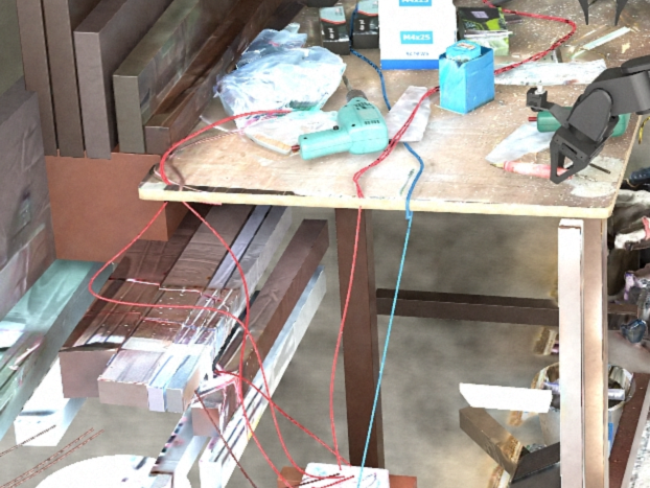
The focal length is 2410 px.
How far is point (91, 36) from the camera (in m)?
3.77
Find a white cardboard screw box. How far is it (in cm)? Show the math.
Position in the image: (425, 3)
Endpoints: (379, 22), (456, 19)
Size in the image = sqrt((456 - 379)**2 + (22 - 19)**2) = 77 px
Actual size ~ 13.3 cm
Distance from the camera = focal length * actual size / size in the image = 2410 * 13.3 / 77 = 416.3 cm
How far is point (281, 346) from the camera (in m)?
3.87
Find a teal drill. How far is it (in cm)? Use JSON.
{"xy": [354, 119], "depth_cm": 384.3}
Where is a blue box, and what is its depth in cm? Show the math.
Position in the image: (472, 90)
Endpoints: (438, 79), (494, 79)
Size in the image = 494 - 438 = 56 px
Actual size ~ 9.4 cm
Distance from the camera = focal length * actual size / size in the image = 2410 * 9.4 / 56 = 404.5 cm
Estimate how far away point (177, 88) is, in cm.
395.3
